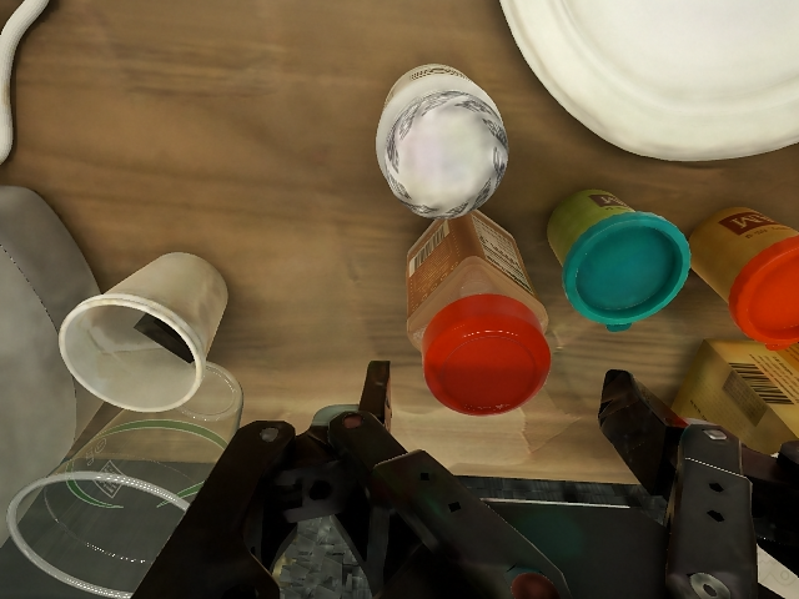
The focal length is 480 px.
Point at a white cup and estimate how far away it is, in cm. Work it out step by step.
Location: (107, 321)
Endpoints: (121, 282), (189, 399)
Apparent size = √((189 - 121)² + (399 - 282)²) = 135 px
Physical size ≈ 6.2 cm
Distance = focal length × physical size / apparent size = 480 × 6.2 / 135 = 22.0 cm
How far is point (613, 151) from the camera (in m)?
0.23
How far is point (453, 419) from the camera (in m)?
0.32
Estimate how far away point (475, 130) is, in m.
0.15
